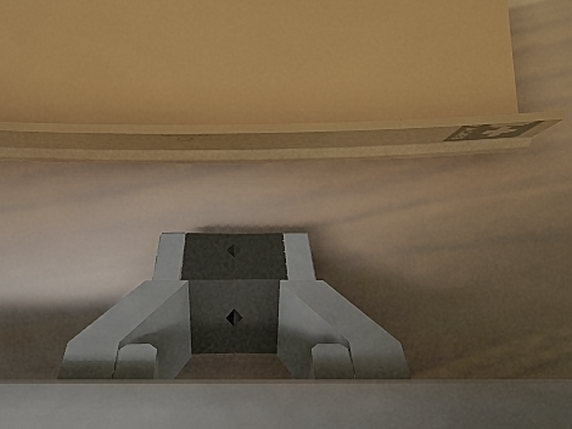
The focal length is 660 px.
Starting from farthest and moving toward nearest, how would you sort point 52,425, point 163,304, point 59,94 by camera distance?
point 59,94, point 163,304, point 52,425

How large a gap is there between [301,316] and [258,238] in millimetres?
20

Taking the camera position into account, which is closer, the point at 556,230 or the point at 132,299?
the point at 132,299

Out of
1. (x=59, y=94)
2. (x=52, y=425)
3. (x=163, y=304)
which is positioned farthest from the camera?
(x=59, y=94)

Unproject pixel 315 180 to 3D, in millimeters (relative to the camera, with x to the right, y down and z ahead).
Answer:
(7, -8, 158)

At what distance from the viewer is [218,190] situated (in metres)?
0.156

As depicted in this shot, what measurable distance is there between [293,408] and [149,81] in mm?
95

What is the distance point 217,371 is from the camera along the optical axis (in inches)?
6.03

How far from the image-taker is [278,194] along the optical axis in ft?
0.516

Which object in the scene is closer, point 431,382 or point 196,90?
point 431,382

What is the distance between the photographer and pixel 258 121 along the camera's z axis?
0.496 ft

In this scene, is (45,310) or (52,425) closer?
(52,425)

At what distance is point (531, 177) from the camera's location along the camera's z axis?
163mm

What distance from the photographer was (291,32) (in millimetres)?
155

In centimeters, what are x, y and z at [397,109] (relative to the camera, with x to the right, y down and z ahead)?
(2.6, -2.5, 15.4)

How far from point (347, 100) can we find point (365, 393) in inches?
3.36

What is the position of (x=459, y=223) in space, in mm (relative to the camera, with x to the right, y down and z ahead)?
(41, 2, 160)

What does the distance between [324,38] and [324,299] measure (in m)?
0.071

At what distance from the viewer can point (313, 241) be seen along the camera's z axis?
15.7 centimetres

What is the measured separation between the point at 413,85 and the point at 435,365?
6.5 centimetres

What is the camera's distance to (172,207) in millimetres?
155

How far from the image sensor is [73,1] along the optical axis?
151 mm

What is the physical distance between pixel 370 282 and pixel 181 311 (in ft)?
0.187
